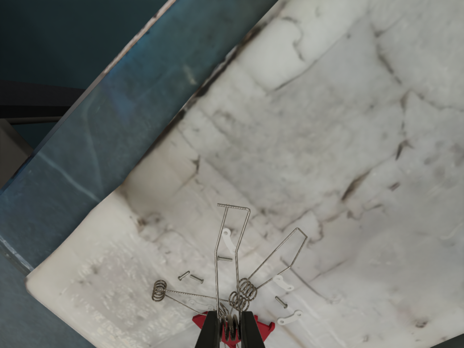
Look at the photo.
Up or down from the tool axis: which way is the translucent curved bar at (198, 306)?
In the gripper frame, pointing straight at the translucent curved bar at (198, 306) requires the gripper to move down.

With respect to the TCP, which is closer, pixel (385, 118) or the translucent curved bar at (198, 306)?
Given pixel (385, 118) and the translucent curved bar at (198, 306), the closer one to the gripper is the translucent curved bar at (198, 306).

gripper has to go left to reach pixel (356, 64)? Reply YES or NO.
NO.

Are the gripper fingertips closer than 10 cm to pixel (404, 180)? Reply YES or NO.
NO.

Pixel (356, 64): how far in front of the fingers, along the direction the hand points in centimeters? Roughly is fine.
Projected onto the approach axis, the distance from the fingertips to pixel (356, 64) comes to 6 cm.

